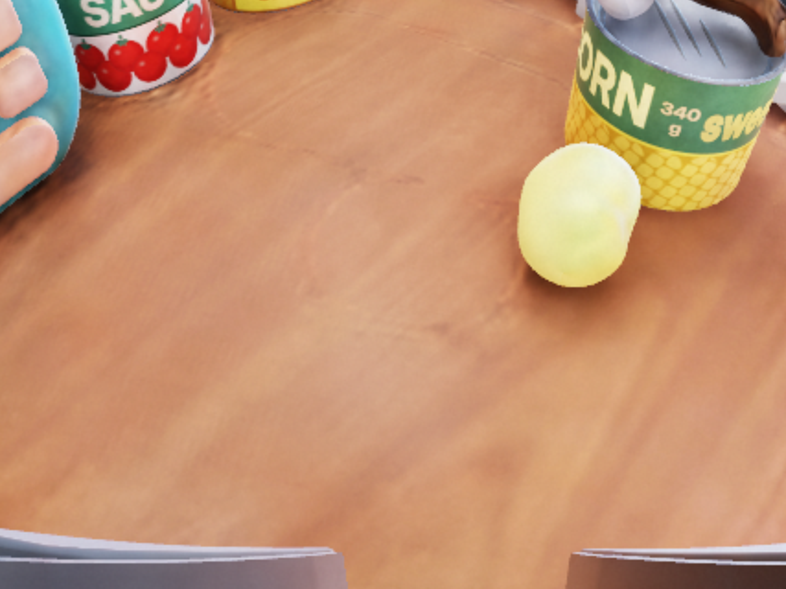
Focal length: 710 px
Q1. Need the left-right offset of pixel <238, 343> wrt the fingertips. No need to be exact.
A1. Around 6 cm to the left.

Q2. Measure the sideways offset of pixel <196, 65> from the jaws. No need to be exact.
A2. That's 11 cm to the left.

Q3. In the gripper frame, how far must I translate up or down so I'm aligned with pixel <196, 65>? No need to be exact.
A3. 5 cm up.

Q4. Along the tool's pointing axis, how far past the tip is pixel <238, 343>? No need to be exact.
A4. It's 11 cm.

Q5. How much reach is still needed along the approach axis to get level with pixel <196, 65>? No need to be exact.
A5. About 22 cm along the axis.

